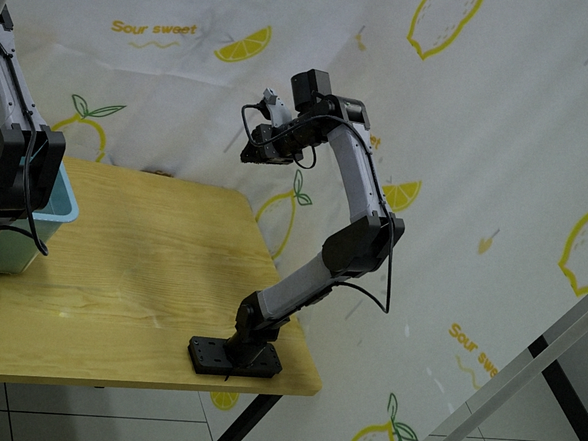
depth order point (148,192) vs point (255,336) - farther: Point (148,192).
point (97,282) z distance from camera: 1.8 metres.
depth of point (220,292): 2.0 metres.
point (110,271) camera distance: 1.9 metres.
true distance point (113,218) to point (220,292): 0.3 metres.
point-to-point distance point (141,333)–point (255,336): 0.2 metres.
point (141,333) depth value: 1.8 metres.
